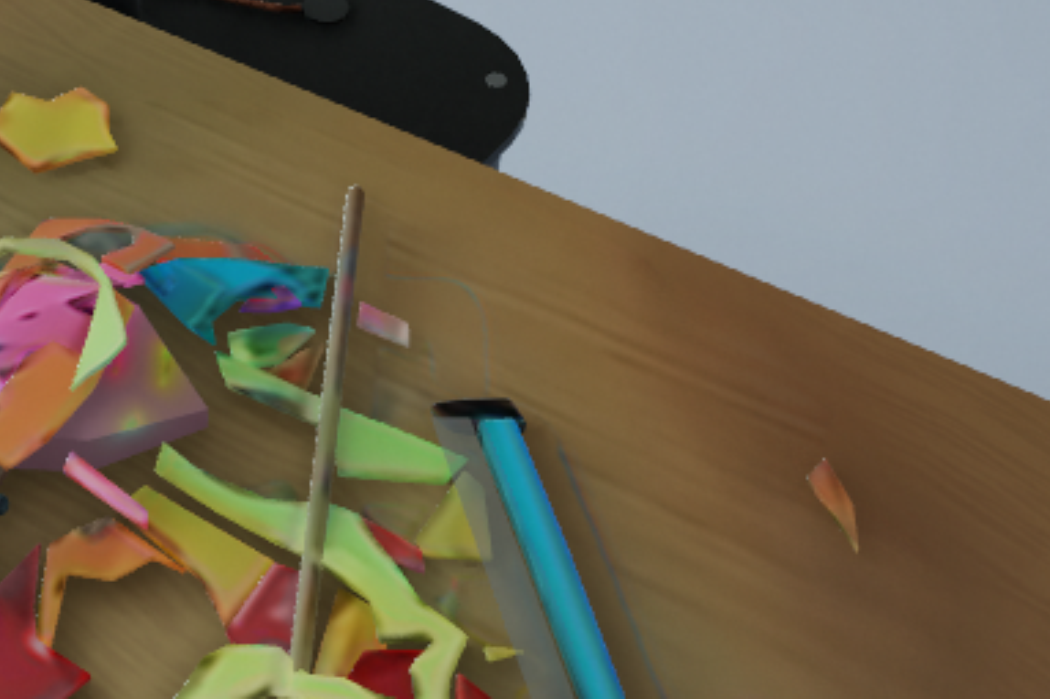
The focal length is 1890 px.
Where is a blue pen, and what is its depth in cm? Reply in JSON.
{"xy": [588, 667], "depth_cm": 45.7}
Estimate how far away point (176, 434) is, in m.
0.50
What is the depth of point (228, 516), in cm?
48.1
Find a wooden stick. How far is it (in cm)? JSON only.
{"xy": [333, 354], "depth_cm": 51.8}
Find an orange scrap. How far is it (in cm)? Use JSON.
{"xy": [42, 393], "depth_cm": 49.0}
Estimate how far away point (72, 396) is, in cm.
49.2
